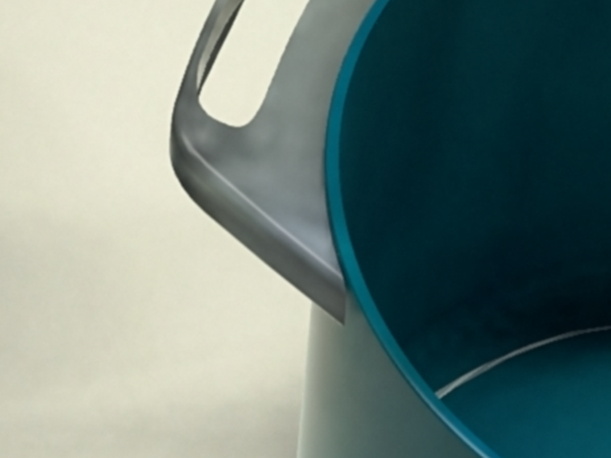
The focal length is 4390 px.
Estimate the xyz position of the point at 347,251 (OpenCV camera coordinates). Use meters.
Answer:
(0.005, 0.002, 0.482)

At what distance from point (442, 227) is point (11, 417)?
6.1 centimetres

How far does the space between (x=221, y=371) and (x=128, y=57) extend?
0.184ft

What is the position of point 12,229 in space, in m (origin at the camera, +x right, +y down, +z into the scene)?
(-0.039, 0.000, 0.588)

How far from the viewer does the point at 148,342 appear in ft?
1.893

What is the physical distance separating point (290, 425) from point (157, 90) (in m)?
0.060

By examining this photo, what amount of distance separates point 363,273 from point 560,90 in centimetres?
3.5

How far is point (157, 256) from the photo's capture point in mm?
586

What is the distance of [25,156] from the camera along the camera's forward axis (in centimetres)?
59.6

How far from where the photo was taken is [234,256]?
1.928 ft

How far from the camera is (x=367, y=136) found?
0.520 metres

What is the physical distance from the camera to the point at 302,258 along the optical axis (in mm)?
484

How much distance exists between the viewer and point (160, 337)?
22.74 inches

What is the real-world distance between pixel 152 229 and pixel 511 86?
65 millimetres

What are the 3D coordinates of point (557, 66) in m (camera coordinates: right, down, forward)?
(0.032, -0.020, 0.549)

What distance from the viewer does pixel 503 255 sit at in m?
0.572

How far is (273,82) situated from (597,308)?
0.099m

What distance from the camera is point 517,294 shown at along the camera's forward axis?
0.579m
